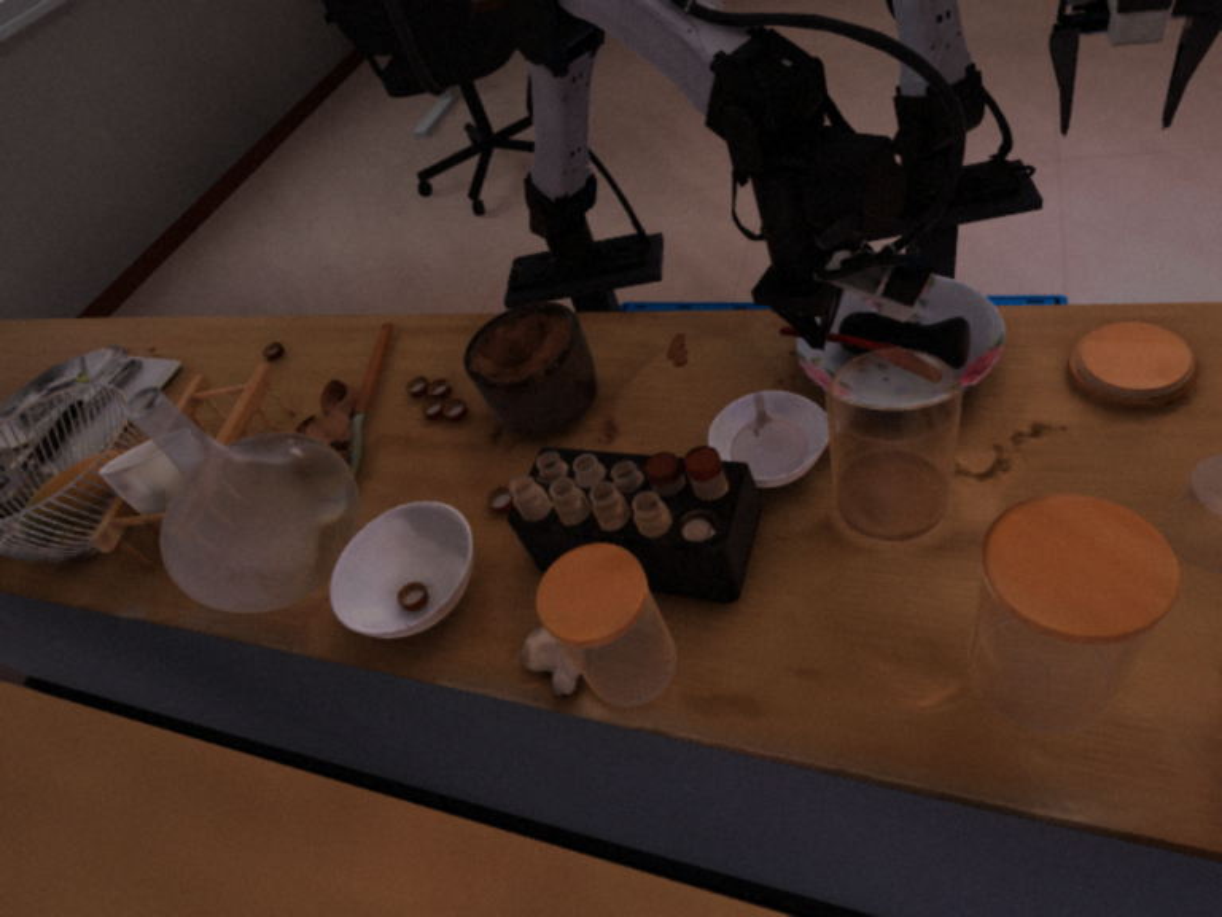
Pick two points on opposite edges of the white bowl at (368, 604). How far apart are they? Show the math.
Actual span ≈ 15.0 cm
Edges: (348, 627), (461, 514)
Span in the image = √((461 - 348)² + (627 - 514)²) = 160 px
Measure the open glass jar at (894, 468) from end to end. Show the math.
Actual span ≈ 16.8 cm
Edges: (894, 349), (894, 544)
Span in the image = 544 - 349 = 195 px
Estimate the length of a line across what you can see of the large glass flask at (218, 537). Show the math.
Actual span ≈ 17.3 cm
Edges: (199, 601), (251, 436)
Span in the image = √((251 - 199)² + (601 - 436)²) = 173 px
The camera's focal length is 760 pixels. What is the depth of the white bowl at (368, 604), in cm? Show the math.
Distance from the camera = focal length · actual span / span in the image = 760 · 15.0 / 160 = 71.2 cm
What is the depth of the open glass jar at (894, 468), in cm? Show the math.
Distance from the camera = focal length · actual span / span in the image = 760 · 16.8 / 195 = 65.5 cm
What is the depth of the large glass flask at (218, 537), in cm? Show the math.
Distance from the camera = focal length · actual span / span in the image = 760 · 17.3 / 173 = 76.0 cm
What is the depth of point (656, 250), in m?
1.04
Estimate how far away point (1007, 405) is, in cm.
73.1
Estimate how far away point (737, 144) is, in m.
0.61
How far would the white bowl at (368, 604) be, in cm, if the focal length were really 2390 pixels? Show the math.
Distance from the camera = focal length · actual span / span in the image = 2390 · 15.0 / 160 = 224.1 cm
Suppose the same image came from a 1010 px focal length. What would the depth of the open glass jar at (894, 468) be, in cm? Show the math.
Distance from the camera = focal length · actual span / span in the image = 1010 · 16.8 / 195 = 87.0 cm
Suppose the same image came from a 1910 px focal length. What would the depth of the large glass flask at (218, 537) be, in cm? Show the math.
Distance from the camera = focal length · actual span / span in the image = 1910 · 17.3 / 173 = 191.0 cm
